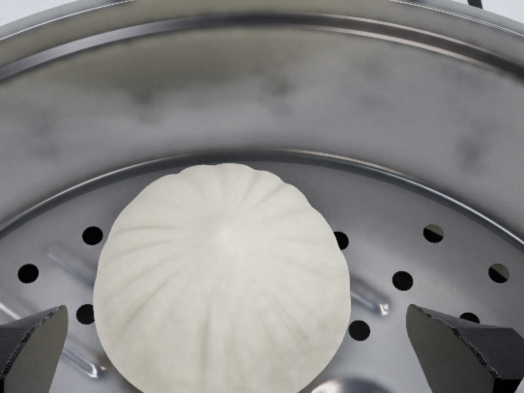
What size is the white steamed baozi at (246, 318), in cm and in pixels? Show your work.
True size: about 7.2 cm
Endpoints: (130, 202), (310, 382)
Size in pixels = sqrt((310 - 130)^2 + (382 - 202)^2) = 255 px
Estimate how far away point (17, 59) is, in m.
0.194
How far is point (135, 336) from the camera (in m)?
0.202
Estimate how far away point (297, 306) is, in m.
0.199
